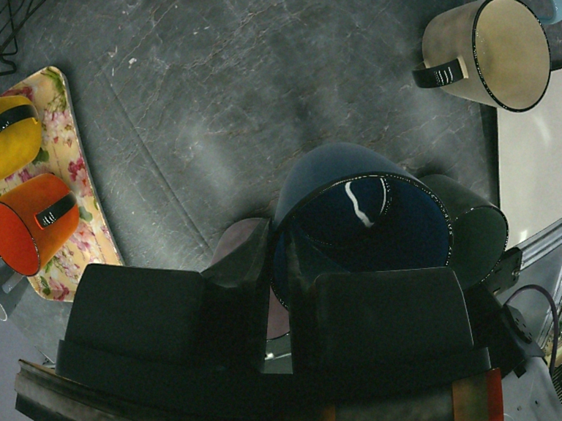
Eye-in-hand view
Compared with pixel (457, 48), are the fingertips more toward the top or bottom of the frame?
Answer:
bottom
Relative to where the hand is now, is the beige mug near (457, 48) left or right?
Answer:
right
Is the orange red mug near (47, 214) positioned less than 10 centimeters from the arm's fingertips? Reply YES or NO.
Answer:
NO
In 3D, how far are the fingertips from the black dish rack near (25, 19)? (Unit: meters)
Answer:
0.265 meters
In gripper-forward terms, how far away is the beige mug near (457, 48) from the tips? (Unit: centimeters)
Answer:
9.7 centimeters
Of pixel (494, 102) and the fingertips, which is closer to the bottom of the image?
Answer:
the fingertips
